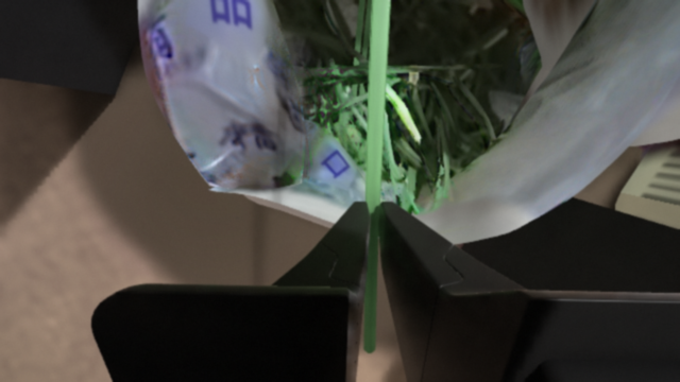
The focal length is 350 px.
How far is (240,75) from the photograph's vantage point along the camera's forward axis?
0.24 m

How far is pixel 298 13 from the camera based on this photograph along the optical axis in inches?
14.66

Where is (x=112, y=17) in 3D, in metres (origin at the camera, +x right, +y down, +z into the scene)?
(-0.241, -0.184, 0.365)

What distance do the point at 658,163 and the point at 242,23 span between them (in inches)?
18.99

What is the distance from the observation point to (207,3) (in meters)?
0.21

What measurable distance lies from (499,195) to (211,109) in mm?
222

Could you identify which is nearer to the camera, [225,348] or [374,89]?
[225,348]

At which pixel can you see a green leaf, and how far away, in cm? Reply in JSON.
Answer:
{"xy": [356, 46], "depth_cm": 34.3}

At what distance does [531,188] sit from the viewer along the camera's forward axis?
0.24m

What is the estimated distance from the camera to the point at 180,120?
0.25 metres

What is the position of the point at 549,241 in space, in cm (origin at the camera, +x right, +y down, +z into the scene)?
(18.6, 4.5, 30.7)

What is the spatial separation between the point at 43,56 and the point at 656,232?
0.50 m

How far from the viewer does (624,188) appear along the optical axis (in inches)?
17.27

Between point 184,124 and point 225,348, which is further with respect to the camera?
point 184,124

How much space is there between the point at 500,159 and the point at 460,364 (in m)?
0.26

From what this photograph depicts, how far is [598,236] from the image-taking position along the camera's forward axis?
0.855ft

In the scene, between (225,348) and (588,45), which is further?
(588,45)

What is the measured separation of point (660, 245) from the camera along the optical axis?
21.4 centimetres
